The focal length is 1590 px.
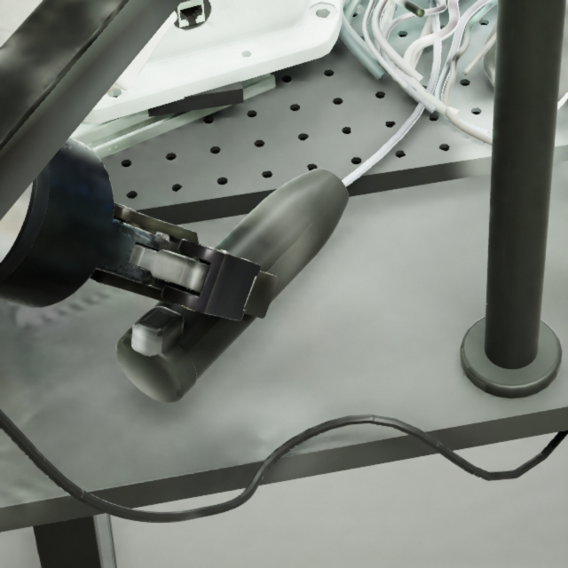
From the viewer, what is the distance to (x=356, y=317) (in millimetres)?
836

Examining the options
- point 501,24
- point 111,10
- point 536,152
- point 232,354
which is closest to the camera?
point 111,10

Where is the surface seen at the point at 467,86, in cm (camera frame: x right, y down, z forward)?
(10.7, -11.6, 93.0)

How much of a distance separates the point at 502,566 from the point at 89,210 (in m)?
1.161

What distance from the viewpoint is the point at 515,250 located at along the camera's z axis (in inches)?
28.69

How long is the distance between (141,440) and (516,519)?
3.372 feet

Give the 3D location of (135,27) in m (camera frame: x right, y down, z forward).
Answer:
(-0.039, -0.067, 0.413)

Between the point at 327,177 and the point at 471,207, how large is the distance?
11.5 cm

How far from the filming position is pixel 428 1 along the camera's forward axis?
98.3 centimetres

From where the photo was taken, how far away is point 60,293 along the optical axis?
65.4cm

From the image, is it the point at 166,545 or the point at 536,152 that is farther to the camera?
the point at 166,545

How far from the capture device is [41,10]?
0.402 m

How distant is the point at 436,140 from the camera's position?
900 millimetres

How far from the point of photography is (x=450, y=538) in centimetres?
173.4

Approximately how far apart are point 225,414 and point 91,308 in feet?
0.338

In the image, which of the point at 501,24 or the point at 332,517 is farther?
the point at 332,517

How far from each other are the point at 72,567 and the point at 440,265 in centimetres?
57.7

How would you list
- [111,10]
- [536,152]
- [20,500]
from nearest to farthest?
[111,10] → [536,152] → [20,500]

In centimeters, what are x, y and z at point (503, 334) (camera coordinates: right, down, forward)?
(10.8, 2.5, 77.7)

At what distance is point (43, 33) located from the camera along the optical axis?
1.304ft

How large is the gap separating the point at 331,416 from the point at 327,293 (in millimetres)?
81

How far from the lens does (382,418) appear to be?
29.70 inches
